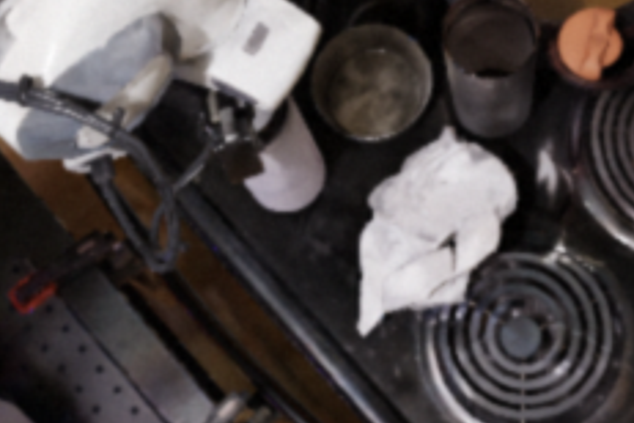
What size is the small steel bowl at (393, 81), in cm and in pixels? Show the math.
Physical span ≈ 11.2 cm
Edges: (329, 124), (413, 40)
Span in pixels = √((413 - 329)² + (124 - 40)²) = 119 px
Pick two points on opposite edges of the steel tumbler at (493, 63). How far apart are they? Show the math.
Physical span ≈ 7.0 cm
Edges: (447, 63), (534, 63)
Span in pixels = 534 - 447 = 87 px
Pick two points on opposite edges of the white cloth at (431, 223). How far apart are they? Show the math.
Physical span ≈ 19.2 cm
Edges: (362, 334), (479, 147)
Span in pixels = √((479 - 362)² + (334 - 147)²) = 221 px
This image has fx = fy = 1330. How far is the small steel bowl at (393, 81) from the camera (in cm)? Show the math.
Distance = focal length × physical span / span in pixels = 1330 × 11.2 / 119 = 125.2 cm
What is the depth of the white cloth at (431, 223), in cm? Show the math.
Distance = focal length × physical span / span in pixels = 1330 × 19.2 / 221 = 115.5 cm
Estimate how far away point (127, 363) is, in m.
1.23
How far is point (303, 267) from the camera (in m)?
1.21
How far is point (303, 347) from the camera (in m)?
1.17
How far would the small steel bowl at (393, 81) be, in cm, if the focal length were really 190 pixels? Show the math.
Distance = focal length × physical span / span in pixels = 190 × 11.2 / 119 = 17.9 cm
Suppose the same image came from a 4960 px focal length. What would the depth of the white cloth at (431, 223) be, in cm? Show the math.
Distance = focal length × physical span / span in pixels = 4960 × 19.2 / 221 = 430.9 cm
